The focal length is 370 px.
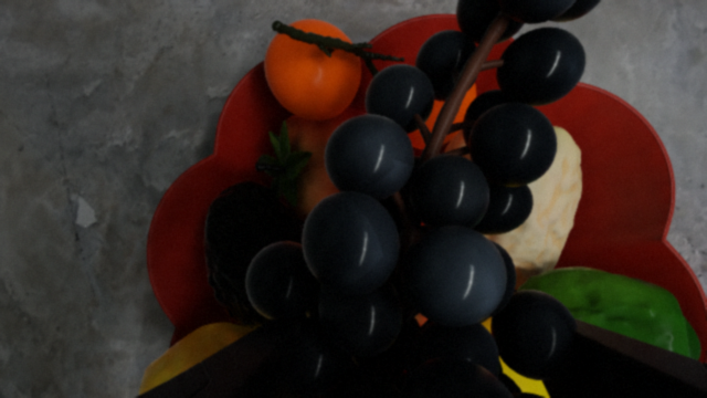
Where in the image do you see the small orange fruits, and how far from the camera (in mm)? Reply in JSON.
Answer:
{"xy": [330, 80], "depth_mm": 153}

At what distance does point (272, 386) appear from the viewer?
64 mm

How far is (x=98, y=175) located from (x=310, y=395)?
0.239m

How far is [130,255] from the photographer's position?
0.791 ft

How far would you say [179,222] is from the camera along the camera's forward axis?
19.3 cm

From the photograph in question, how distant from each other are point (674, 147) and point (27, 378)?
421 mm

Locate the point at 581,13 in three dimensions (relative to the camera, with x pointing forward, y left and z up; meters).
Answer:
(0.095, -0.058, 0.047)

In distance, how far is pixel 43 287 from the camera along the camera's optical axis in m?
0.246

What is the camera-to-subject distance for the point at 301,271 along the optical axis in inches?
3.19

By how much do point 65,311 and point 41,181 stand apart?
3.46 inches

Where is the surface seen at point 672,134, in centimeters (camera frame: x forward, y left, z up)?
(21.1, -18.0, 3.6)

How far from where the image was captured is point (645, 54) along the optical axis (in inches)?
8.45

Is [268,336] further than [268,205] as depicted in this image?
No

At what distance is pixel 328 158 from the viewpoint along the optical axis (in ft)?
0.235

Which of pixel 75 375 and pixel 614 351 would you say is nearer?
pixel 614 351

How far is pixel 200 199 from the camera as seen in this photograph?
0.645 ft

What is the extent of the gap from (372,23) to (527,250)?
0.533 ft

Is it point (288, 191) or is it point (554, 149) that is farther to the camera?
point (288, 191)
